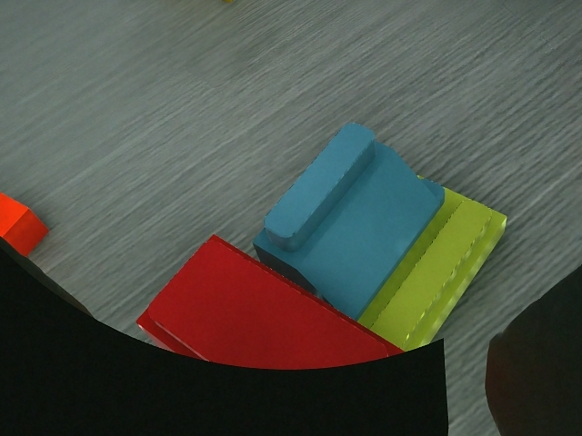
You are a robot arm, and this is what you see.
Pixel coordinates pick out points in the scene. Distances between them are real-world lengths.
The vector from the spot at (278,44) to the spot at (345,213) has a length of 122 mm.
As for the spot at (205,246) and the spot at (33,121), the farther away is the spot at (33,121).
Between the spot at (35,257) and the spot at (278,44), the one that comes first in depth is the spot at (35,257).
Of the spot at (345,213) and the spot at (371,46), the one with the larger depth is the spot at (371,46).
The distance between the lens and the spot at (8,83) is 293 mm.
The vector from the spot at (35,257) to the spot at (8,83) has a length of 103 mm.
